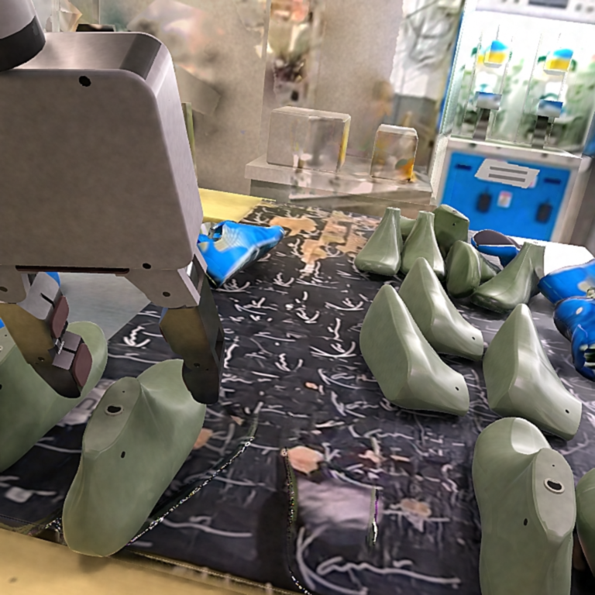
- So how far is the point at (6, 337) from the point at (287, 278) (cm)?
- 55.9 centimetres
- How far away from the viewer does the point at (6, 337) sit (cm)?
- 50.1 centimetres
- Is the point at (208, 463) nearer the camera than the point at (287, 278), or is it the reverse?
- the point at (208, 463)
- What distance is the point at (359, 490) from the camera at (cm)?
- 52.4 centimetres
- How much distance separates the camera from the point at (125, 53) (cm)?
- 26.2 centimetres
